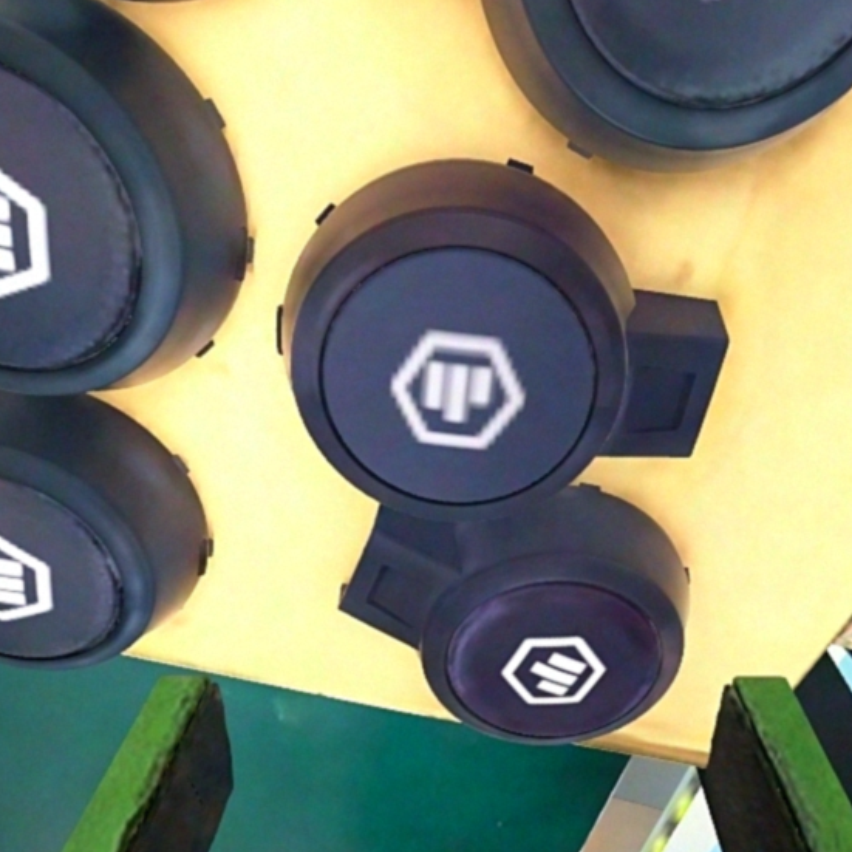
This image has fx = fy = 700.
(1) Edge to edge, how wide is the dark round casing at (x=603, y=651) (metres)?
Solution: approximately 0.063 m
(2) Hey, how wide's the dark cap at (x=473, y=402) (metres)?
Solution: approximately 0.063 m
(3) How far into the scene is the dark cap at (x=473, y=402), counting from the camera (metres)?
Solution: approximately 0.166 m
(4) Compute the depth of the dark housing at (x=644, y=337) in camera coordinates. (Unit: metres)
Solution: approximately 0.169 m
